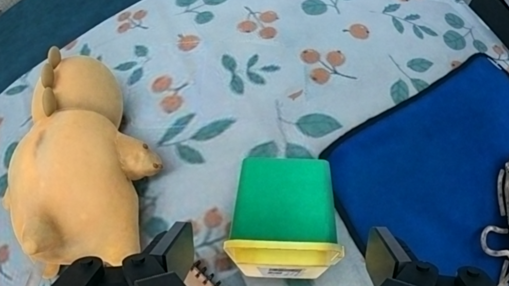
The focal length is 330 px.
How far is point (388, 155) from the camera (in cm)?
29.3
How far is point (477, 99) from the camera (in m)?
0.305
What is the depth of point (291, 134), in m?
0.305
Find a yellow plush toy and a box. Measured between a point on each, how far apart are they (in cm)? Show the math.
Yellow plush toy: pixel (64, 149), depth ≈ 20.4 cm
Box: pixel (297, 231), depth ≈ 19.5 cm
Offset across the image ≈ 17.3 cm
Depth offset = 20.4 − 19.5 = 0.9 cm
Distance = √(offset across the image² + depth offset²) = √(17.3² + 0.9²) = 17.3 cm
